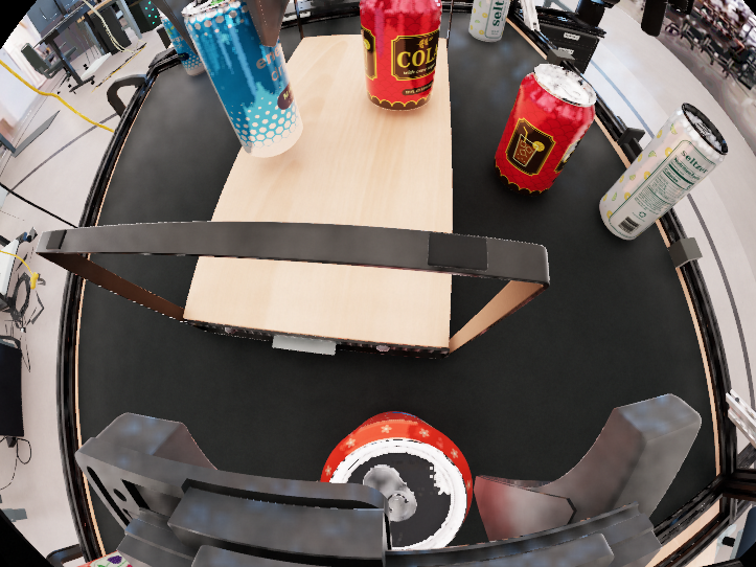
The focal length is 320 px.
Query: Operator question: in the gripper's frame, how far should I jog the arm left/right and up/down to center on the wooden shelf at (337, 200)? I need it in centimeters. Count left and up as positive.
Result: 5, 14
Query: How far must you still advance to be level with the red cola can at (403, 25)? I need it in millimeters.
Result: 115
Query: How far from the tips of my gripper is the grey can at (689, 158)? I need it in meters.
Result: 0.30
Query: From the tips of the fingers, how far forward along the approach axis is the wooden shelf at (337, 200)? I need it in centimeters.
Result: 14
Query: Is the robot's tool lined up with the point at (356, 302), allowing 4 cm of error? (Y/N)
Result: N
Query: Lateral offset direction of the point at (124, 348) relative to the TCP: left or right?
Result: left
